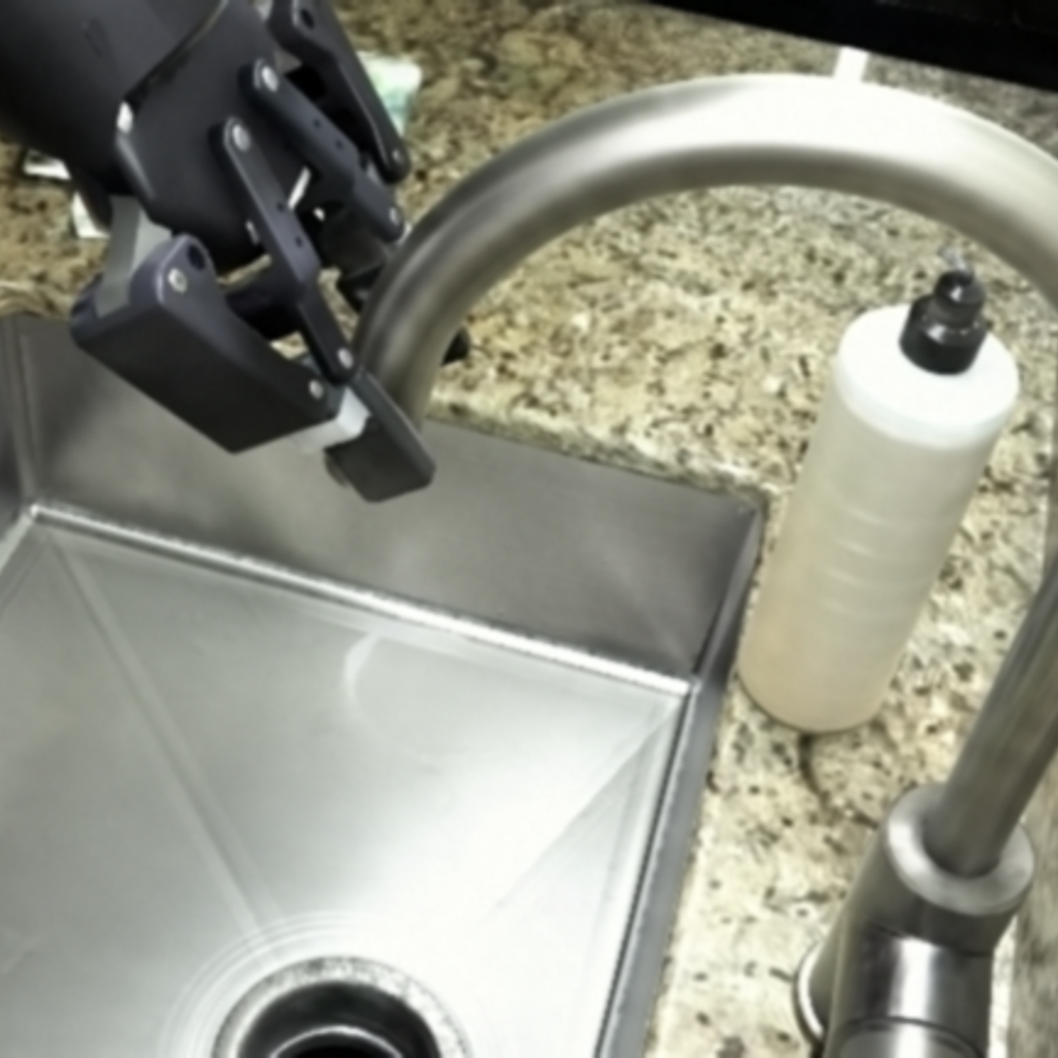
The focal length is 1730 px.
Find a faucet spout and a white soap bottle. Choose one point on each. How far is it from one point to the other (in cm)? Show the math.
Faucet spout: pixel (446, 282), depth ~ 40.4 cm
White soap bottle: pixel (914, 422), depth ~ 57.3 cm
Gap across the image ~ 16.0 cm
Depth gap = 57.3 - 40.4 = 16.9 cm
Distance = sqrt(gap across the image**2 + depth gap**2) = sqrt(16.0**2 + 16.9**2) = 23.3 cm
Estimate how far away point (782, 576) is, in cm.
65.9
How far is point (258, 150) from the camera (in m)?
0.401
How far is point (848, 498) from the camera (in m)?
0.608
